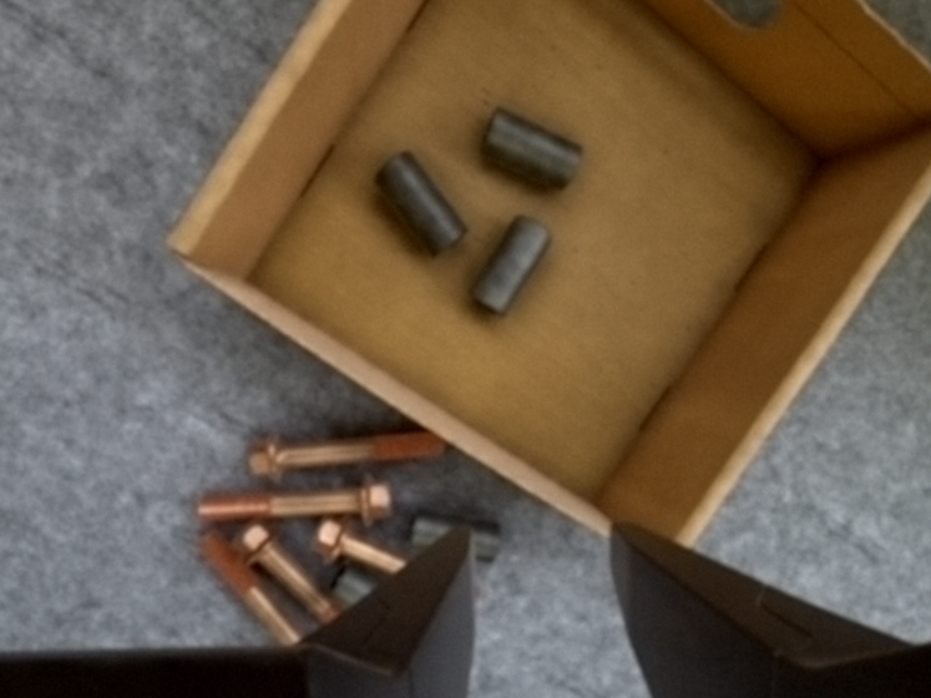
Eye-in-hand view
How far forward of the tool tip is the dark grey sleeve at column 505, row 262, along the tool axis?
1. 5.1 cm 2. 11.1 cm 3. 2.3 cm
2
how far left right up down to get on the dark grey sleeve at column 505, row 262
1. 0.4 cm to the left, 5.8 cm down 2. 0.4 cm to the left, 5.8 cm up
2
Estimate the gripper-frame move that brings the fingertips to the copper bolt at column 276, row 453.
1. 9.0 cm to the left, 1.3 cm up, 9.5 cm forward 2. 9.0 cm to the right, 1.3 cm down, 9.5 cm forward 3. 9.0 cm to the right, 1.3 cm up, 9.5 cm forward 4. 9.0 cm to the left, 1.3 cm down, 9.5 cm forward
4
